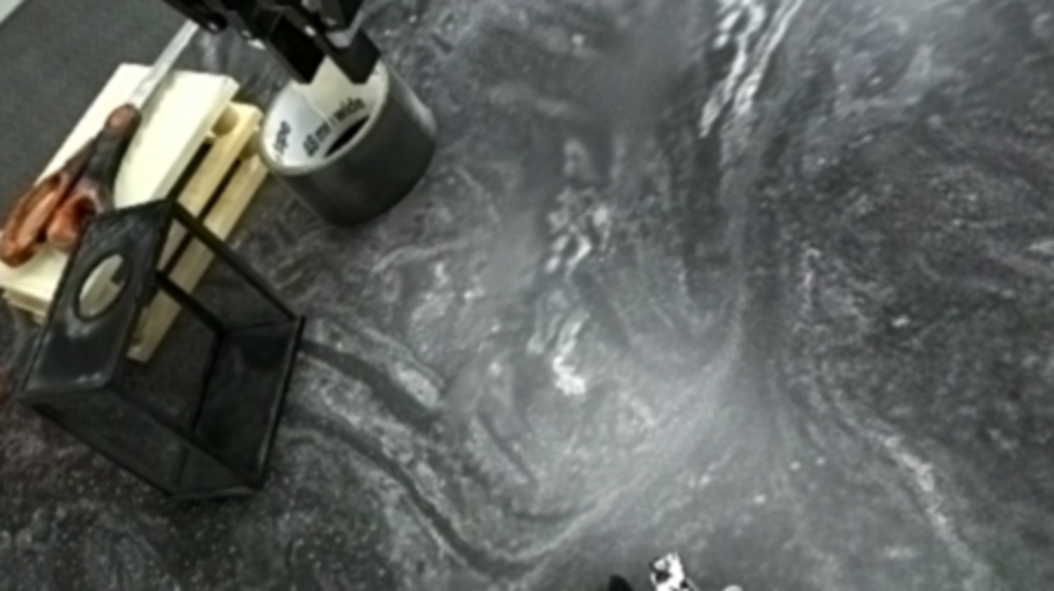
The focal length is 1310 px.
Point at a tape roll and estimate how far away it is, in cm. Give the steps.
Position in the image: (288, 133)
Opposite edges: (292, 193), (404, 81)
Span in pixels = √((404 - 292)² + (193 - 81)²) = 158 px
Physical span ≈ 8.5 cm
Distance from the camera = focal length × physical span / span in pixels = 1310 × 8.5 / 158 = 70.5 cm
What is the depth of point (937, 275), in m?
0.531
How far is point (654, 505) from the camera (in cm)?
53.0
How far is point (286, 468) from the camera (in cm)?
63.7
